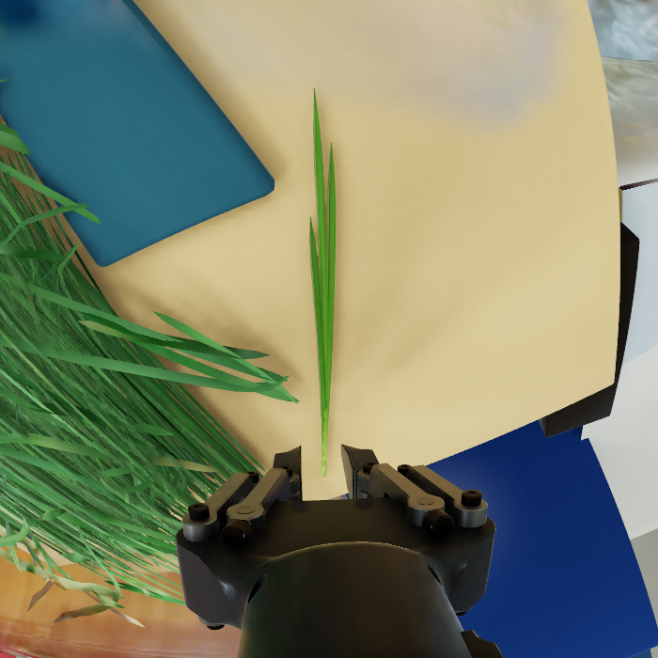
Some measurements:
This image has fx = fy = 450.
Which one is less deep in the scene, the blue rectangular slab @ 154,185 or the green chive stalk @ 326,267? Return JSON.
Answer: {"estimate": "blue rectangular slab"}
So how far away from us is pixel 290,476 in this picture in m? Return JSON.
Answer: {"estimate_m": 0.161}
How far into the scene is pixel 368,164, counting from the camera in m? Return JSON.
Answer: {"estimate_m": 0.163}
How far do you reckon pixel 531,13 is from the green chive stalk @ 326,267 in m? Return JSON.
Answer: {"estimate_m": 0.133}
how far pixel 170,551 from pixel 368,164
In m, please. Return JSON.
Answer: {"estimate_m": 0.244}
Depth reading at pixel 531,13 in m? Return JSON.
Answer: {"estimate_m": 0.123}
Need depth of pixel 184,544 from the camera. In m, please. Return JSON.
Answer: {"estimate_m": 0.106}
